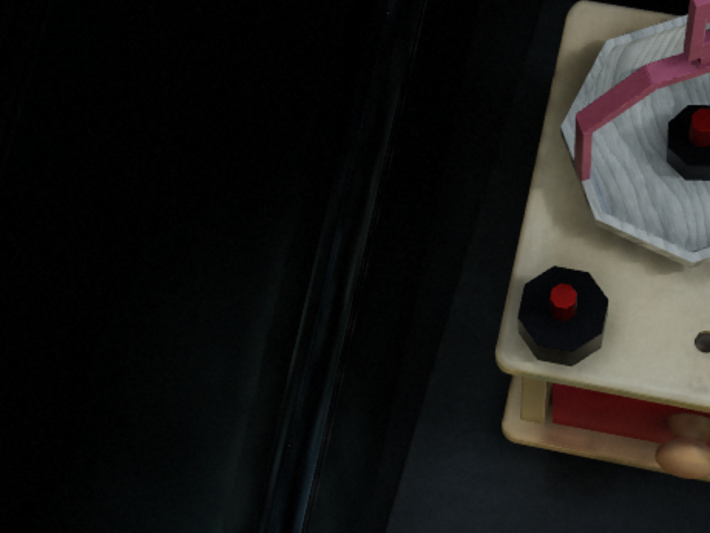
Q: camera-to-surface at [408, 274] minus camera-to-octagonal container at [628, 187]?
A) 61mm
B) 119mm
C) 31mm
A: B
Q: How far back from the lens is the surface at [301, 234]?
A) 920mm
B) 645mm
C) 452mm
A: A
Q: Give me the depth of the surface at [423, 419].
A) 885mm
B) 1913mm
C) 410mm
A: A
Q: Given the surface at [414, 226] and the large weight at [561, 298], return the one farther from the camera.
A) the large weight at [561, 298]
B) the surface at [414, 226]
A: B
